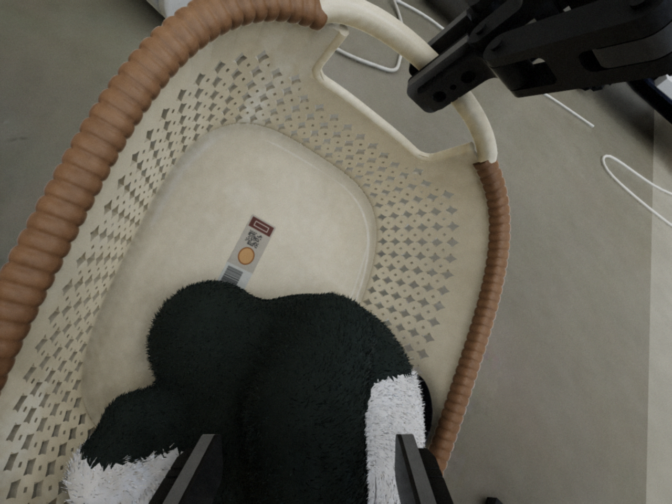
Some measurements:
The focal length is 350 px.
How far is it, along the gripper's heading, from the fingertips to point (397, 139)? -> about 4.0 inches
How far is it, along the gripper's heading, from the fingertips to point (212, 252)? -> about 4.3 inches
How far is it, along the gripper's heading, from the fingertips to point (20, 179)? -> about 6.6 inches
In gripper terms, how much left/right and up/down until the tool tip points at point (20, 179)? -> left: 10.1 inches, then up: 4.8 inches
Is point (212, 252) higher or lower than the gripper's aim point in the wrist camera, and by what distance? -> up: 2.7 inches
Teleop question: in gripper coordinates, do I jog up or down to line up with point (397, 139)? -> up
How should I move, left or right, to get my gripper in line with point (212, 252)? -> left
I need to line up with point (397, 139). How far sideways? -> right: 2.0 inches
